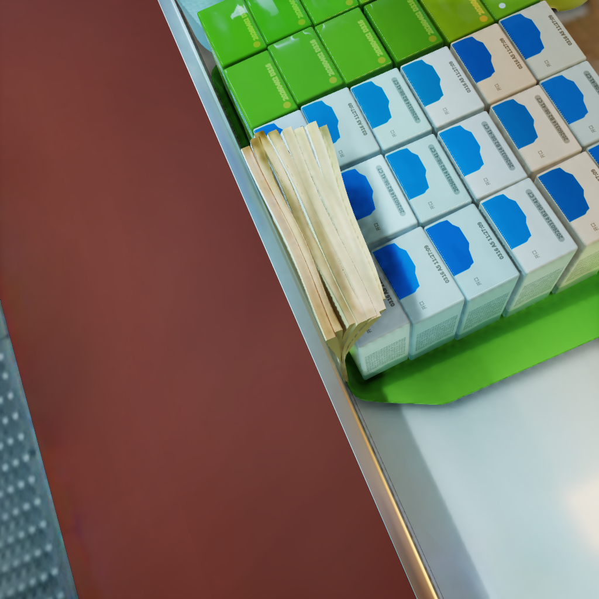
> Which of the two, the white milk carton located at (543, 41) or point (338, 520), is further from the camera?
point (338, 520)
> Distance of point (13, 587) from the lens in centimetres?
129.6
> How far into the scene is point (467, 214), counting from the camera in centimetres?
50.0
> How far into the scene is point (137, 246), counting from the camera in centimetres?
149.5
